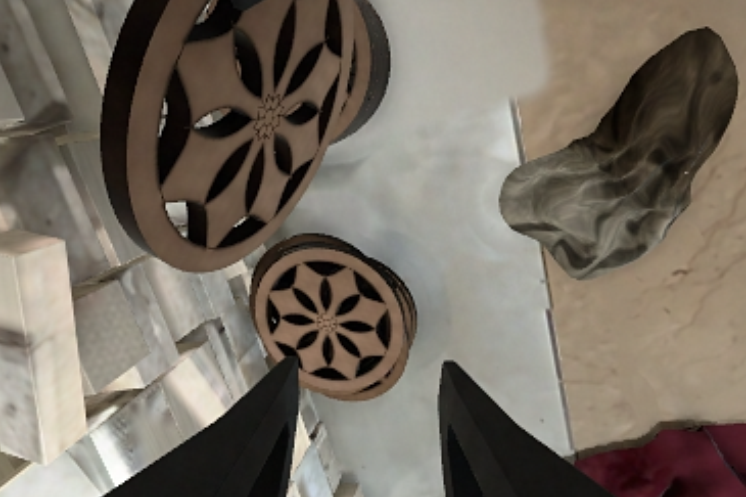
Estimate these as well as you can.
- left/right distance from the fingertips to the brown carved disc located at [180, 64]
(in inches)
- left: 2.1 inches
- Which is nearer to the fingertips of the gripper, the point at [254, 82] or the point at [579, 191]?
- the point at [254, 82]
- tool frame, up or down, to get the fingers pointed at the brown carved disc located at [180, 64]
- up
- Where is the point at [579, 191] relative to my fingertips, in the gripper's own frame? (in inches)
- right: 6.6 inches, down: 2.3 inches, forward: 11.1 inches
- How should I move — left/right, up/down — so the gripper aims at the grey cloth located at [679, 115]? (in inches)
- right: 9.1 inches, up: 0.1 inches
